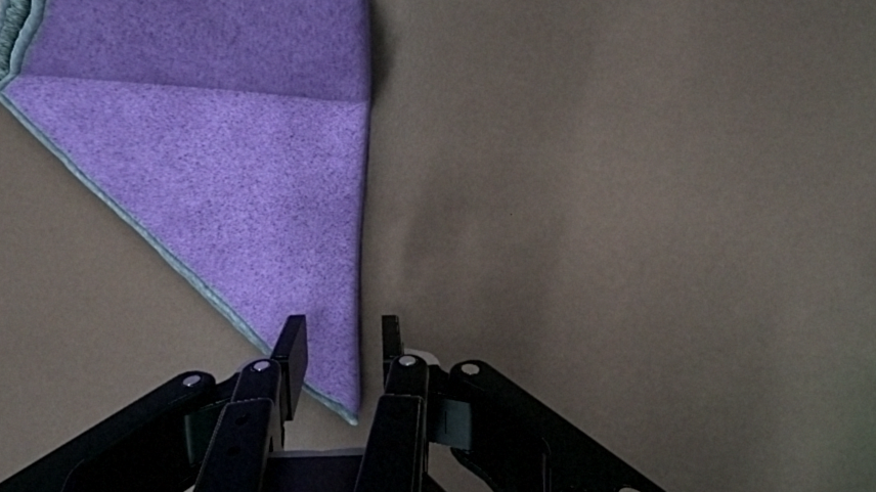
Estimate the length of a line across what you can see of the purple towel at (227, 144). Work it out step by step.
Real size ≈ 14.7 cm
Edges: (38, 138), (368, 150)
Size in the image = √((368 − 38)² + (150 − 138)²) = 330 px
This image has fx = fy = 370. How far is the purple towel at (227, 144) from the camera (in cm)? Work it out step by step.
Depth = focal length × real size ÷ size in the image = 370 × 14.7 ÷ 330 = 16.5 cm
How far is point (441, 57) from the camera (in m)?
0.178
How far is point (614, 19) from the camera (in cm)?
18.2
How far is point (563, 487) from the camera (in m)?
0.070
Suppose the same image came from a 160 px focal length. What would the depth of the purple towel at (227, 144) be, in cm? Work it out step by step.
Depth = focal length × real size ÷ size in the image = 160 × 14.7 ÷ 330 = 7.1 cm
